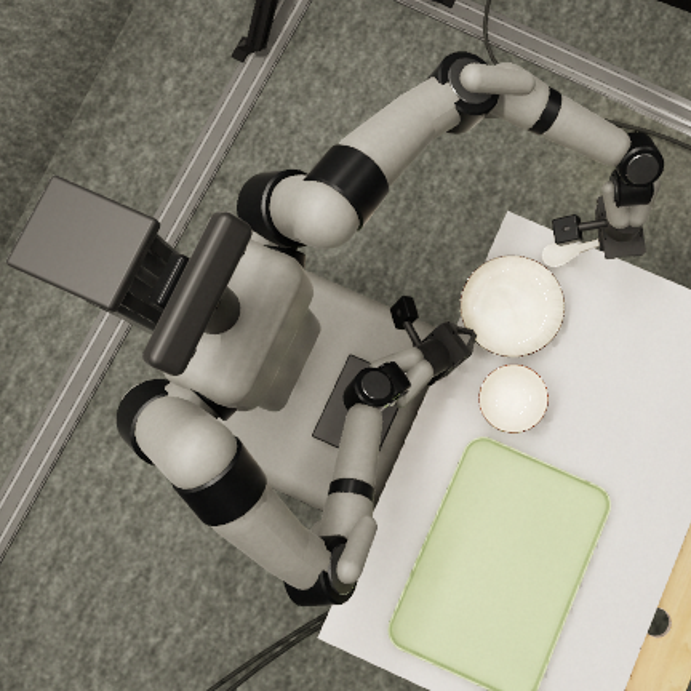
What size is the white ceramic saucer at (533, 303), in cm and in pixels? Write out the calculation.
True span ≈ 17.9 cm
Opposite edges: (460, 306), (564, 306)
Apparent span = 564 - 460 = 104 px
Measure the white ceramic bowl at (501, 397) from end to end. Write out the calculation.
True span ≈ 11.7 cm
Opposite edges: (478, 399), (548, 399)
Apparent span = 548 - 478 = 70 px
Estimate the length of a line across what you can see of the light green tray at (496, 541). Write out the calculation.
True span ≈ 37.8 cm
Opposite edges: (455, 674), (547, 463)
Apparent span = √((547 - 455)² + (674 - 463)²) = 230 px
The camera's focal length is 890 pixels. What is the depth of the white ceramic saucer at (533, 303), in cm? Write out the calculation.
Distance from the camera = focal length · true span / apparent span = 890 · 17.9 / 104 = 153.2 cm
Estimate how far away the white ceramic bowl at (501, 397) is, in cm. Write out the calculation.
Distance from the camera = focal length · true span / apparent span = 890 · 11.7 / 70 = 148.8 cm
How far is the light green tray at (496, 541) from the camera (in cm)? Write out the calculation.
Distance from the camera = focal length · true span / apparent span = 890 · 37.8 / 230 = 146.3 cm
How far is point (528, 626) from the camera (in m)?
1.467
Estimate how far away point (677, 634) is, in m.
1.489
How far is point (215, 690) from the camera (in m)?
2.009
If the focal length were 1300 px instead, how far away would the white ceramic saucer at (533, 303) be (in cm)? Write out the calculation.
Distance from the camera = focal length · true span / apparent span = 1300 · 17.9 / 104 = 223.7 cm
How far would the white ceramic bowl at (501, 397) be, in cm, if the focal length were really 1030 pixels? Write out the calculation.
Distance from the camera = focal length · true span / apparent span = 1030 · 11.7 / 70 = 172.2 cm
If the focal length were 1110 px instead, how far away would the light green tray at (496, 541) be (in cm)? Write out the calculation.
Distance from the camera = focal length · true span / apparent span = 1110 · 37.8 / 230 = 182.4 cm
